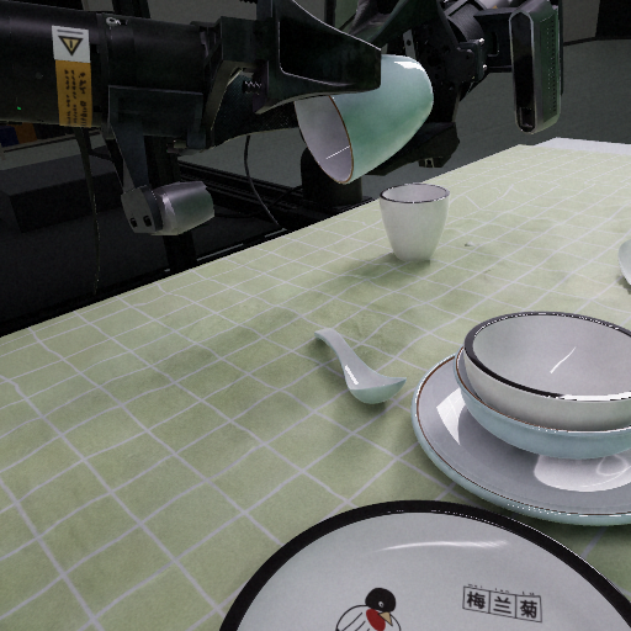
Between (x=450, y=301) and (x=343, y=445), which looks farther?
(x=450, y=301)

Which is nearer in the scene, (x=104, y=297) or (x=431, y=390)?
(x=431, y=390)

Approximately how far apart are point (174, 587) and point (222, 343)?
0.254 m

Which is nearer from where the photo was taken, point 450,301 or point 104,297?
point 450,301

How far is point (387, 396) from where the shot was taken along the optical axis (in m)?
0.400

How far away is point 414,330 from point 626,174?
0.601 metres

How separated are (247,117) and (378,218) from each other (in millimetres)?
431

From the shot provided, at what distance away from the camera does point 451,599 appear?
0.896 feet

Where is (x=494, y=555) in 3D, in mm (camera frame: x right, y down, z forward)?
(90, 120, 289)

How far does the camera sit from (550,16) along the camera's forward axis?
36.5 centimetres

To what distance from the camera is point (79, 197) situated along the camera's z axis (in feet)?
3.524

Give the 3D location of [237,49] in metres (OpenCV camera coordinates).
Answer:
(-0.036, -0.122, 0.265)

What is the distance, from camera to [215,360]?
0.499 metres

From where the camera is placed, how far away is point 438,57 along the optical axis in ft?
1.350

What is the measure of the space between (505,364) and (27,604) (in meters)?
0.317

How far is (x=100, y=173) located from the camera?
1.099 m

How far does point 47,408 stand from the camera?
45.4 cm
